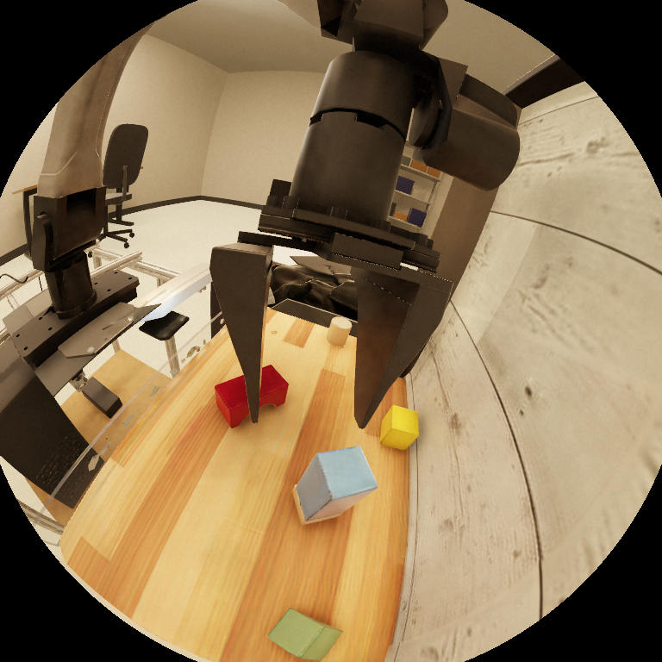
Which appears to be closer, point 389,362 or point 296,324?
point 389,362

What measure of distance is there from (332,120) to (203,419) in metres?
0.23

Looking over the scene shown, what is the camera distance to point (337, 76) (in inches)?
3.12

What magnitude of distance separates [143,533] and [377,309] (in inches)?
8.58

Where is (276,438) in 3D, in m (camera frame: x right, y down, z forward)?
(-0.047, 0.093, 0.195)

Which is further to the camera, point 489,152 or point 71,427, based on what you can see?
point 71,427

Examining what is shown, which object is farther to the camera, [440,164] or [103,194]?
[103,194]

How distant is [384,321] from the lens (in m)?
0.12

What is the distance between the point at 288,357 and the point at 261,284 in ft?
0.68

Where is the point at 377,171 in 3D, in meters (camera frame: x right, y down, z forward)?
(0.022, -0.075, 0.098)

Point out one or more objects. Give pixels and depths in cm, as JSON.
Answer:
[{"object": "yellow cube", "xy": [399, 429], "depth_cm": 20.0}, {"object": "blue rectangular block", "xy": [344, 486], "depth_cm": 10.6}, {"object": "cylinder", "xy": [335, 327], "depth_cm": 31.5}]

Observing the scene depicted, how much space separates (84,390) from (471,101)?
870 mm

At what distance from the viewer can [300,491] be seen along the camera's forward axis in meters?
0.14

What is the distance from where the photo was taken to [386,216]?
116mm

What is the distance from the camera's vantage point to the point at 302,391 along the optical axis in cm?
24.8

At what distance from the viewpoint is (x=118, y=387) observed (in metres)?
0.51

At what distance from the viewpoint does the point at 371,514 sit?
0.510ft

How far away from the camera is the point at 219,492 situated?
0.14 meters
